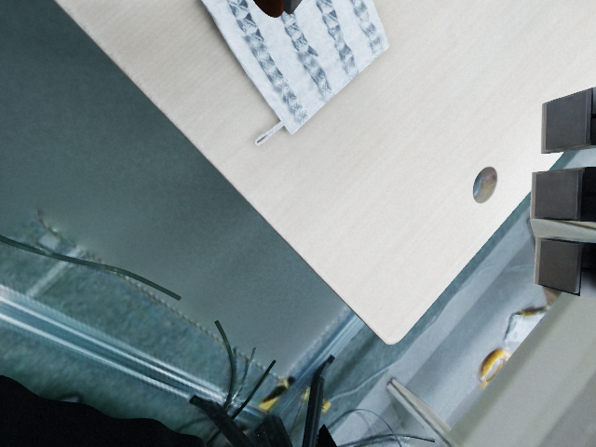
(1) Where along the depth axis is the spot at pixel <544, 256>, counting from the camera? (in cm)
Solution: Around 16.8 centimetres.
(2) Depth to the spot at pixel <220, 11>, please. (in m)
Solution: I'd say 0.212 metres.
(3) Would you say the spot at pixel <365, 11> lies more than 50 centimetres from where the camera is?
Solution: No.
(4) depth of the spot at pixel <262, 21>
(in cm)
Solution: 22.5 centimetres or so.
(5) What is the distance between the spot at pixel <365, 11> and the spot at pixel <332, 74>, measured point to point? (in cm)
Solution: roughly 6.1 centimetres
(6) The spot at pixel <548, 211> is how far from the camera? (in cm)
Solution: Approximately 16.8 centimetres.
